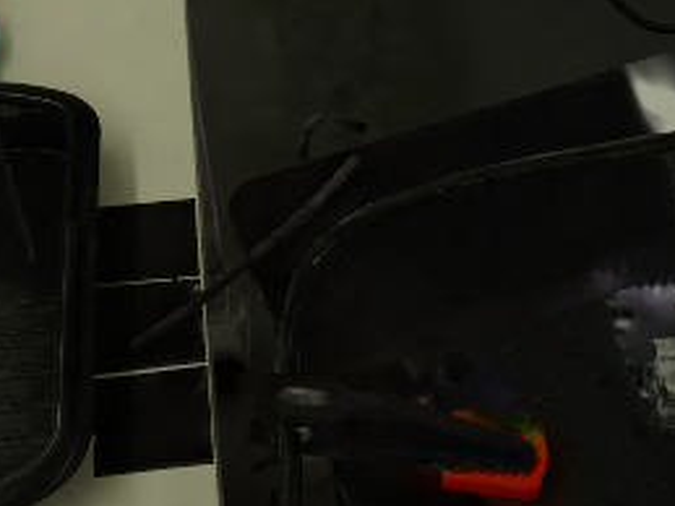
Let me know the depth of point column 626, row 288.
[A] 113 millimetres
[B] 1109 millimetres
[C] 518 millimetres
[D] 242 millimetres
C

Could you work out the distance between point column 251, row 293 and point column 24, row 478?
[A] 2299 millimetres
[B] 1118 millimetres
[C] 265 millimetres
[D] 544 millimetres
B

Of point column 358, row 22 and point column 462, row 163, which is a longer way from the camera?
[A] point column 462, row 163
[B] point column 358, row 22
B

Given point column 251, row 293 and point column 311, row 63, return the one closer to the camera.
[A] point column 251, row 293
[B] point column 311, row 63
A

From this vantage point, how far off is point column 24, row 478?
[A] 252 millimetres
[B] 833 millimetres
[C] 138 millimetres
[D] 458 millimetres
D

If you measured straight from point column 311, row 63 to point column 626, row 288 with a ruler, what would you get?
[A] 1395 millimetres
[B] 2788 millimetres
A

